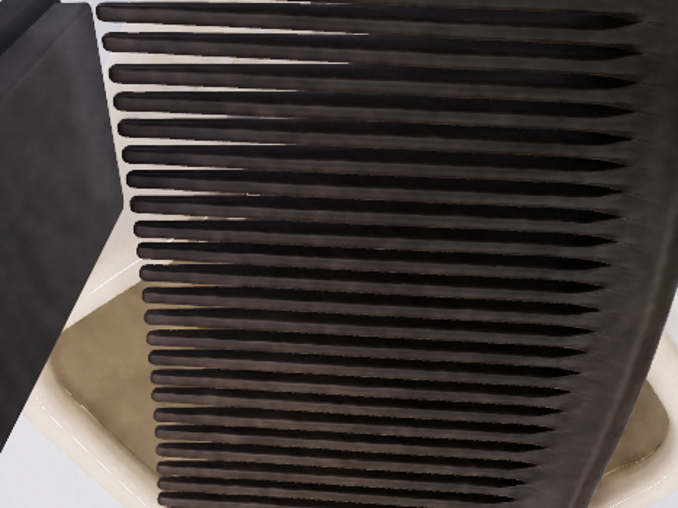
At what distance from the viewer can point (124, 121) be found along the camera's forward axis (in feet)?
0.334

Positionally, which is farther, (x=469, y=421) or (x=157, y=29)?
(x=157, y=29)

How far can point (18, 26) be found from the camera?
0.310 ft

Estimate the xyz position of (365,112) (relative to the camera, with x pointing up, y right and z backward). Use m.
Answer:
(0.012, 0.002, -0.097)

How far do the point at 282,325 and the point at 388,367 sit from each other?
11 millimetres

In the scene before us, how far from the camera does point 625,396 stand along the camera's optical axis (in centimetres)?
11.2

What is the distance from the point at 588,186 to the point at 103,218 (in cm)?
4.3

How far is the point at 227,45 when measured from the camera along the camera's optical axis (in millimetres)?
96

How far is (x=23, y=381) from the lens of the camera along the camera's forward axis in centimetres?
8.2

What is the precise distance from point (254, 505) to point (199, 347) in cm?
2.3

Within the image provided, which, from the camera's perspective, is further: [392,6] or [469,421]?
[469,421]

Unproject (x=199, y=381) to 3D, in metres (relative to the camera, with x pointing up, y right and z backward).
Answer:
(-0.013, -0.014, -0.118)

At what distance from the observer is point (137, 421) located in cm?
18.4

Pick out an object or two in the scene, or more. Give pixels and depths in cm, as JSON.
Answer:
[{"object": "black comb", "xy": [411, 253], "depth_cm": 10.7}]

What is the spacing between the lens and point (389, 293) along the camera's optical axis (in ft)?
0.357

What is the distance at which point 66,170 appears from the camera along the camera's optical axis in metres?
0.094
